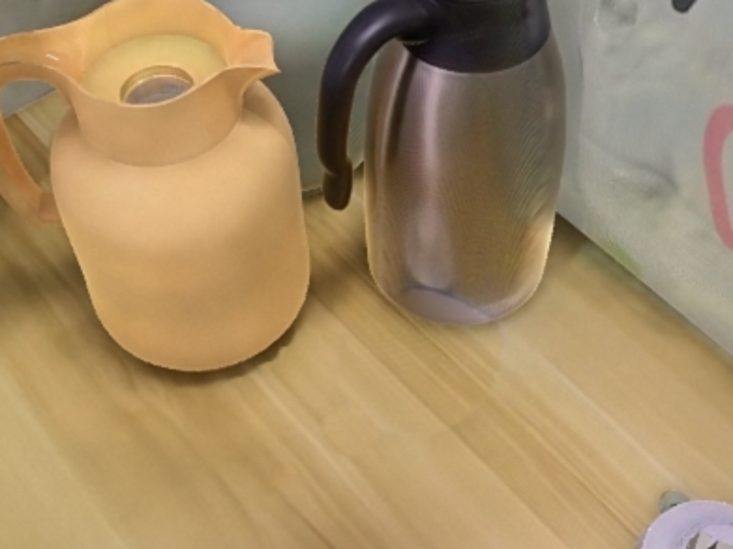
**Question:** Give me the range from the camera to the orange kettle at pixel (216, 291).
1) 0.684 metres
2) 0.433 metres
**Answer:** 1

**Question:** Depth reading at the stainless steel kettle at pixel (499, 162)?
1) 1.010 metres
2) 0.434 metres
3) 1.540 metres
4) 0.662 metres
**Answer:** 4

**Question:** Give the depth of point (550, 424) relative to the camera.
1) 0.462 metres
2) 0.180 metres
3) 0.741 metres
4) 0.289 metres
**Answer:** 3

